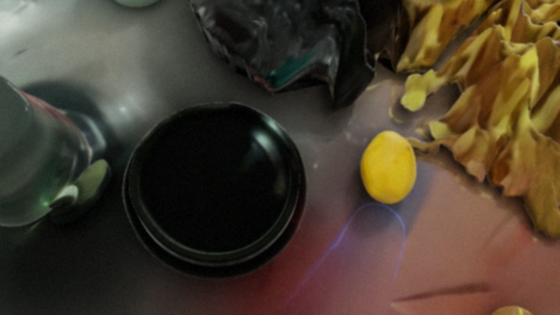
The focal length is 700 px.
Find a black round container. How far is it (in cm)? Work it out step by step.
Pixel: (211, 157)
Edge pixels: (152, 254), (280, 126)
Apparent size = sqrt((280 - 152)^2 + (254 - 126)^2) = 181 px
True size ≈ 17.0 cm
Distance from the camera = focal length * true size / apparent size = 700 * 17.0 / 181 = 65.7 cm
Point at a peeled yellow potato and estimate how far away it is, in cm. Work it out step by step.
Pixel: (392, 185)
Edge pixels: (388, 131), (388, 203)
Apparent size = 203 - 131 = 72 px
True size ≈ 7.8 cm
Distance from the camera = focal length * true size / apparent size = 700 * 7.8 / 72 = 75.8 cm
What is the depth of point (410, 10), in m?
0.761
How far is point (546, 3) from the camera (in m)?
0.817
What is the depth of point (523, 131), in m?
0.735
